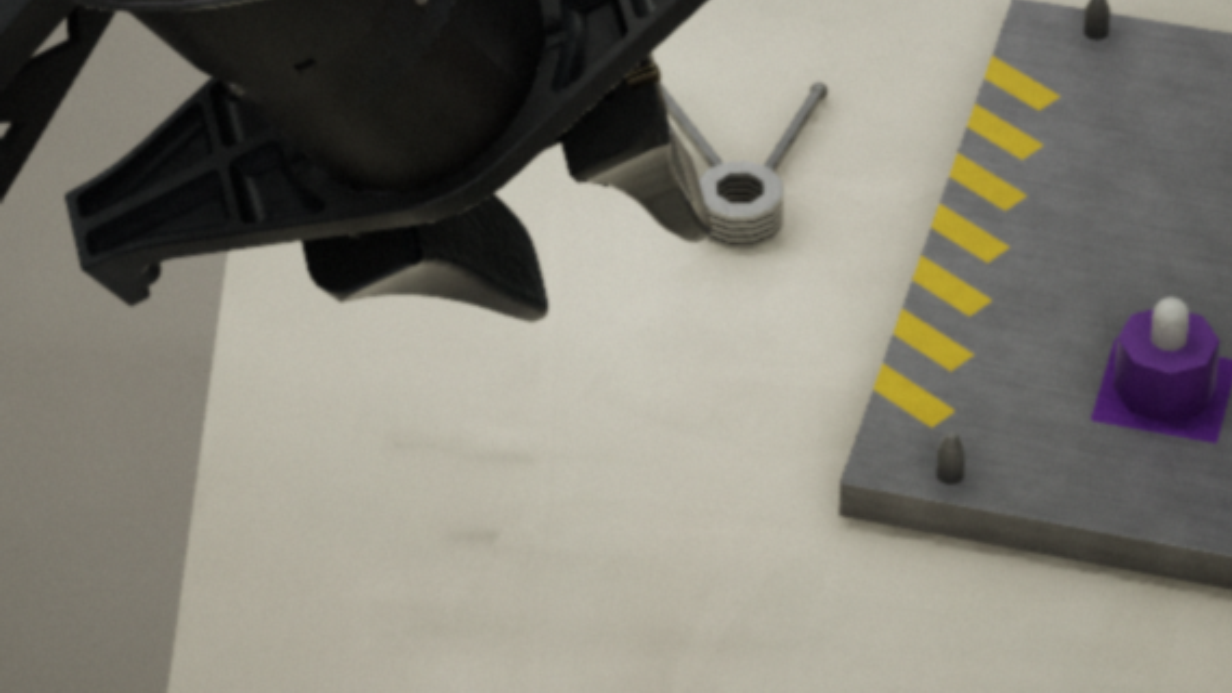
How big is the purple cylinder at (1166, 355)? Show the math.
Physical size ≈ 3.3 cm
Edges: (1160, 422), (1173, 297)
Size in the image = √((1173 − 1160)² + (422 − 297)²) = 126 px
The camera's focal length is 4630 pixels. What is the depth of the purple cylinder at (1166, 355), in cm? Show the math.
Distance from the camera = focal length × physical size ÷ size in the image = 4630 × 3.3 ÷ 126 = 121.3 cm
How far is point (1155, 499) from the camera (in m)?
1.150
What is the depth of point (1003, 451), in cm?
116.3
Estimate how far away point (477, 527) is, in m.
1.160
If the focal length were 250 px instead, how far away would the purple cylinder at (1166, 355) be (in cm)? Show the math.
Distance from the camera = focal length × physical size ÷ size in the image = 250 × 3.3 ÷ 126 = 6.5 cm
